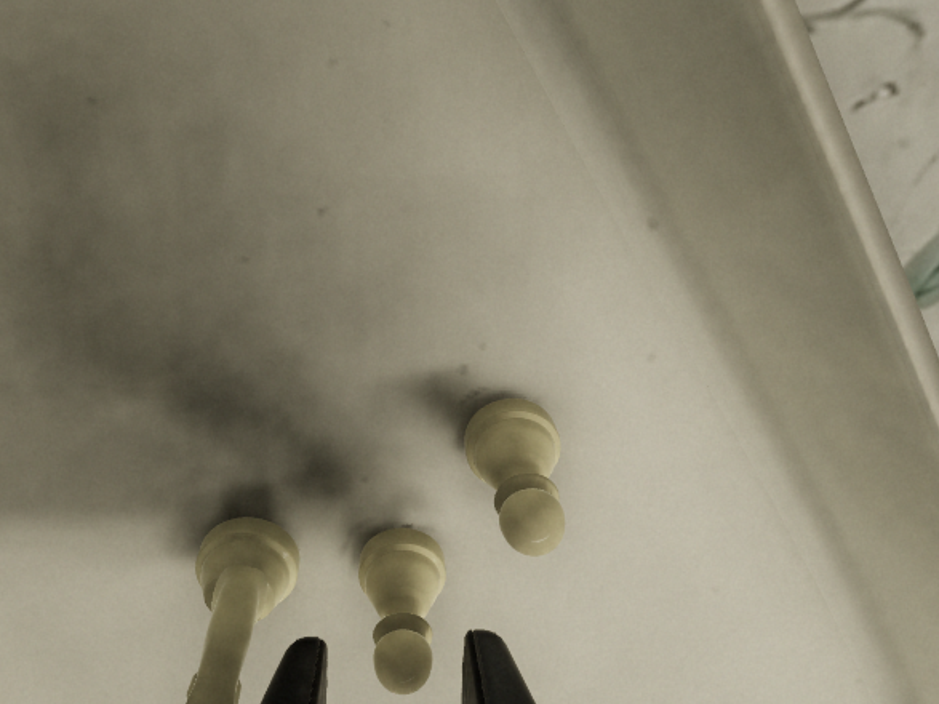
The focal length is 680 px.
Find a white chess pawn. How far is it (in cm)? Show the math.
Pixel: (407, 580)
Edges: (402, 528), (402, 694)
Size in pixels = 694 − 528 = 166 px
Real size ≈ 2.5 cm
Distance = focal length × real size ÷ size in pixels = 680 × 2.5 ÷ 166 = 10.2 cm
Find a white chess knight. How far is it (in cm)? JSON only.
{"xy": [240, 584], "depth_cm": 10.3}
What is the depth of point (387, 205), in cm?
9.7
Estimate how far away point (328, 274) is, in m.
0.101
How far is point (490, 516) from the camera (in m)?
0.117
